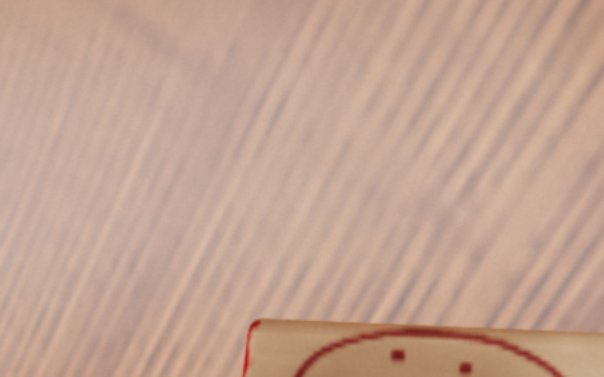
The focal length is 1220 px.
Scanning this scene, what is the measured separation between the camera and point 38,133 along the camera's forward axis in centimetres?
18.2

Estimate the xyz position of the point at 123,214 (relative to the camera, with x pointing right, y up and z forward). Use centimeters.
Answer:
(-2.6, -0.4, 18.3)

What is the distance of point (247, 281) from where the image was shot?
0.18 meters

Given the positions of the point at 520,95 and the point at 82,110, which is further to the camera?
the point at 82,110

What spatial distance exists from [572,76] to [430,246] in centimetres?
3.2

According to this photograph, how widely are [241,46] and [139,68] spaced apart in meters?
0.02

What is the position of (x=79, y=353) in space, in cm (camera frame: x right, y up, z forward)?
(-3.5, -2.6, 19.7)

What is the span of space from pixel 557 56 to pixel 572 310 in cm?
3.6

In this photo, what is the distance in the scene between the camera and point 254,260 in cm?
17.9

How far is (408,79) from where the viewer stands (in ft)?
0.53

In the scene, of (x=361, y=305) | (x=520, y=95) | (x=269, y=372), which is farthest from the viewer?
(x=361, y=305)

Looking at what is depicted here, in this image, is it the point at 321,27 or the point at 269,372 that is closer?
the point at 269,372

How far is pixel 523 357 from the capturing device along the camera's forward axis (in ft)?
0.28

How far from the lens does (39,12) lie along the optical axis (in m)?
0.17

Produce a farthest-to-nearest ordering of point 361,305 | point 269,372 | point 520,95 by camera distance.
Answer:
1. point 361,305
2. point 520,95
3. point 269,372

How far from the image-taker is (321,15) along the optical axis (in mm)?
161

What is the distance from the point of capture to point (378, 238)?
0.561 feet

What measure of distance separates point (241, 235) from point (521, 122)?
4.6 centimetres

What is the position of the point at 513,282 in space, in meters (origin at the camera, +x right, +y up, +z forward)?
(0.029, -0.013, 0.167)

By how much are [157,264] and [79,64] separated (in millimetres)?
32

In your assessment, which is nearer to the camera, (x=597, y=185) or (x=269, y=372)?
(x=269, y=372)

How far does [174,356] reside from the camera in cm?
19.1
